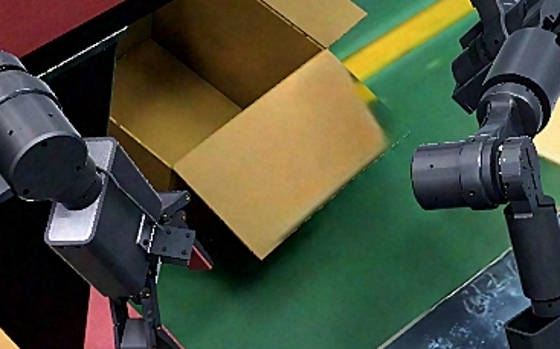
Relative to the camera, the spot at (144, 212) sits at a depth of 4.7 feet.
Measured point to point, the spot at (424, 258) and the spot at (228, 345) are 1.2 feet apart.
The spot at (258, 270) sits 9.0 feet from the camera.
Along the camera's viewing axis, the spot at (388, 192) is 9.4 feet out.
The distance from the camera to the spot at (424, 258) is 9.2 feet.
